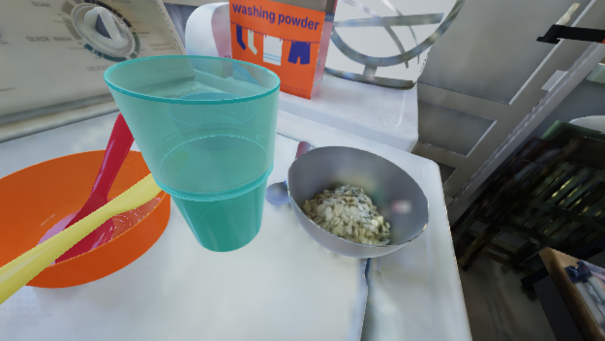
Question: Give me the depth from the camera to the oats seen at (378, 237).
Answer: 18.0 cm

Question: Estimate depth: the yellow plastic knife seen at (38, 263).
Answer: 10.6 cm

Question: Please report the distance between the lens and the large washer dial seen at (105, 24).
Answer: 31.4 cm

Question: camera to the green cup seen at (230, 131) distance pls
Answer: 9.7 cm

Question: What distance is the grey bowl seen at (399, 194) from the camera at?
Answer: 20.1 cm

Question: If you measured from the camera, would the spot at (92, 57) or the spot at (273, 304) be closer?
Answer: the spot at (273, 304)

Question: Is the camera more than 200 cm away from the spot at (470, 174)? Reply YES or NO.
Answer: NO

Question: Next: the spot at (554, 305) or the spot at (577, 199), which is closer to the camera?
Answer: the spot at (554, 305)

